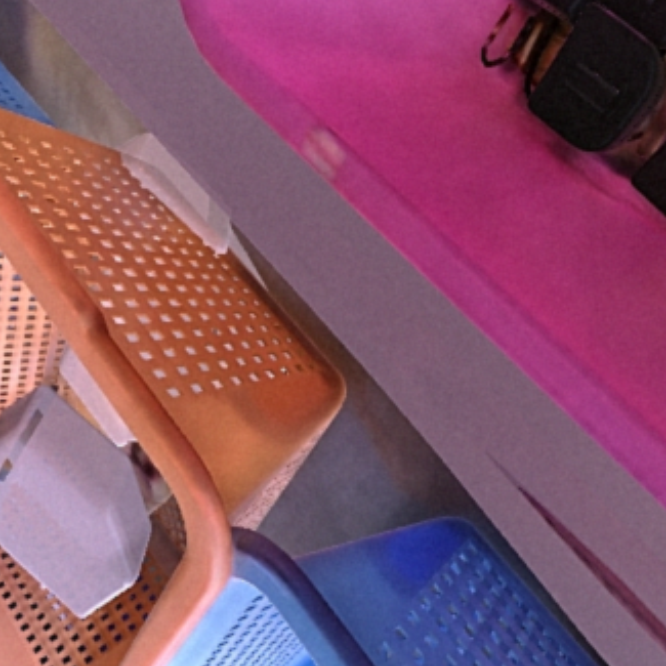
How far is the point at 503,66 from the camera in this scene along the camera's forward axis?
1.536 feet

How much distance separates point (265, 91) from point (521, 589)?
26.1 cm

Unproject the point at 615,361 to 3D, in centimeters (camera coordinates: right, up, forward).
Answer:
(11.5, -1.1, 20.5)

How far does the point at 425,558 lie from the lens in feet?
0.72

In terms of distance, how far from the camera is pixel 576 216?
304mm

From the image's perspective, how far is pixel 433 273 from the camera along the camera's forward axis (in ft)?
0.74

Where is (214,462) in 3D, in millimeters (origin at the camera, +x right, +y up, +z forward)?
(-37, -43, 191)

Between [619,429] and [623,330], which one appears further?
[623,330]

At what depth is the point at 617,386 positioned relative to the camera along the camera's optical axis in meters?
0.19

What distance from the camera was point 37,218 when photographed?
239 millimetres

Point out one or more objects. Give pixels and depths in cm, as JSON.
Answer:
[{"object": "blue mesh basket", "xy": [322, 589], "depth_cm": 17.9}, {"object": "orange basket", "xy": [236, 427], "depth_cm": 21.0}]

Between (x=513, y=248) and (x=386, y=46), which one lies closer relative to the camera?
(x=513, y=248)

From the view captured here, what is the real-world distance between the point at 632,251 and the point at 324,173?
7.41 inches

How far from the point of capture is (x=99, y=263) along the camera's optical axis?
23.9cm

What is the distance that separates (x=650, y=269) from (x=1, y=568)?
1.645 feet

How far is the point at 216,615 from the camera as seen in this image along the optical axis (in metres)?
0.21

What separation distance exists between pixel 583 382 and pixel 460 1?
1.135 ft
